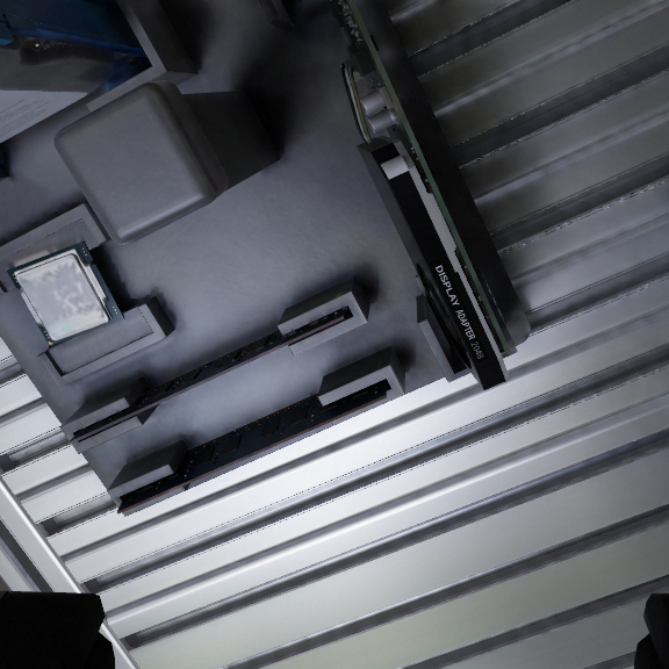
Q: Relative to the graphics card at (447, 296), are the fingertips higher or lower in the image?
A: lower
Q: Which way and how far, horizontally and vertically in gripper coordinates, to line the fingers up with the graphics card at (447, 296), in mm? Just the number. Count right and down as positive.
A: (+21, +22)
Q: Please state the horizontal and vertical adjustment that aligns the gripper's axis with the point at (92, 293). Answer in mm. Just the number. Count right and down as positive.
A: (-124, +47)
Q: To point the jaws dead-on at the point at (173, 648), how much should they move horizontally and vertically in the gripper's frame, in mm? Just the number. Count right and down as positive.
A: (-115, +256)
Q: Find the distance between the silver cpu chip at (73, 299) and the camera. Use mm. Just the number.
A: 308
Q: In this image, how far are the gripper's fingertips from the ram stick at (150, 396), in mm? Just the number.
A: 247
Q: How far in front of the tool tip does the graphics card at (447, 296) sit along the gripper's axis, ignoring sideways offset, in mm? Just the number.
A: 155
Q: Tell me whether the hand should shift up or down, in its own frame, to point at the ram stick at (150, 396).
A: down
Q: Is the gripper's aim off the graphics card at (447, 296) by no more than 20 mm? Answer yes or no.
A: no
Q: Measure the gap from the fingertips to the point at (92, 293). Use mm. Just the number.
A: 256
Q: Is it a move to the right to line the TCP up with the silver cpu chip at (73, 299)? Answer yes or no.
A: no
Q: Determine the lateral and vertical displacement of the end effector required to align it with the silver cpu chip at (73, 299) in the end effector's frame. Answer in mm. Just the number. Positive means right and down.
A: (-132, +50)
